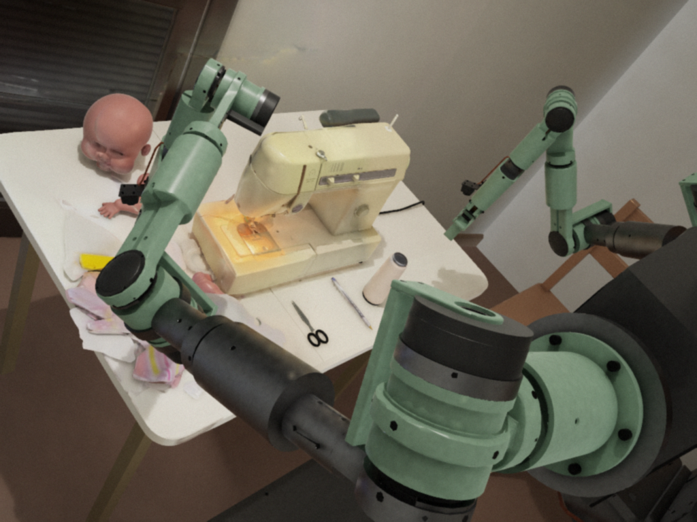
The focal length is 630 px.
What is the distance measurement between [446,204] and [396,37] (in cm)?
99.7

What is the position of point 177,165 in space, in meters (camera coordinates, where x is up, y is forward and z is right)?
(0.109, 0.722, -0.195)

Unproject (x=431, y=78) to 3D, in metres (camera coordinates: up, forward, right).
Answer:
(0.605, 2.096, 0.276)

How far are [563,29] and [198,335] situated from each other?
78.18 inches

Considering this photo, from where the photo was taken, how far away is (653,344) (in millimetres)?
606

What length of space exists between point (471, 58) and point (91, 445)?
163.6 centimetres

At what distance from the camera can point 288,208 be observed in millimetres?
1147

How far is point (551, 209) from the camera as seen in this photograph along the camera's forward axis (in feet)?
4.432

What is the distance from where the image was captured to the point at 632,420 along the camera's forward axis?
0.538 m

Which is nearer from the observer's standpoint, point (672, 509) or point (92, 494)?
point (672, 509)

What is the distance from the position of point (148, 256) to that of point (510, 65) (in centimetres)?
184.6

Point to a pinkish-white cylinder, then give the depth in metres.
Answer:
(375,297), 1.348 metres

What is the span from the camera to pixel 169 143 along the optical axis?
2.881ft

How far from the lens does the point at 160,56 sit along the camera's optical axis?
1655mm

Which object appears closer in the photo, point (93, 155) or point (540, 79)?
point (93, 155)

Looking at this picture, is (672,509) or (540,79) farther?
(540,79)

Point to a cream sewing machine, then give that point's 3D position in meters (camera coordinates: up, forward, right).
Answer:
[277,239], at (0.042, 1.244, -0.140)

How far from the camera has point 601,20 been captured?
86.76 inches

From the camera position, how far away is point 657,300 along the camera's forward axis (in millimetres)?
595
